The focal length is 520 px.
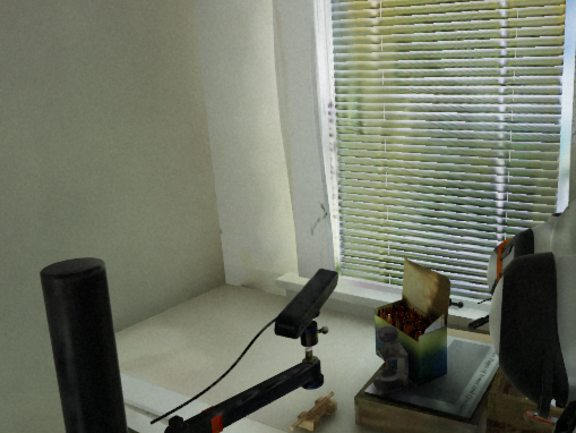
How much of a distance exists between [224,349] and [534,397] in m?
1.031

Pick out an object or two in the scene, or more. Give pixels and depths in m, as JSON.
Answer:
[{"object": "thin book", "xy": [466, 367], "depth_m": 0.961}, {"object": "brown rectangular box", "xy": [398, 422], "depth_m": 0.902}]

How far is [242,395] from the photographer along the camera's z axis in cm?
72.0

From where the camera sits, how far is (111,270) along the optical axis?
4.748 feet

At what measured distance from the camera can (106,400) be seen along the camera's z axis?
39.4 cm

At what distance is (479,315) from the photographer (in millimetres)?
1133

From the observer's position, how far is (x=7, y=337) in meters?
1.296

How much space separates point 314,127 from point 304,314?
71.7 cm

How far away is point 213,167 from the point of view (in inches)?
64.46

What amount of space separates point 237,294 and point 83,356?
1.259 m

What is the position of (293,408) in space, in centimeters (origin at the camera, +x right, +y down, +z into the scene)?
(3.0, 36.6, 103.9)

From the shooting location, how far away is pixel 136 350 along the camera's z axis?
4.476 feet

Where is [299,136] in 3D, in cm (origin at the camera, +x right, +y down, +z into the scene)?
(5.0, -20.4, 136.1)

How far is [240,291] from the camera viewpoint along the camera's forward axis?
1.646 m
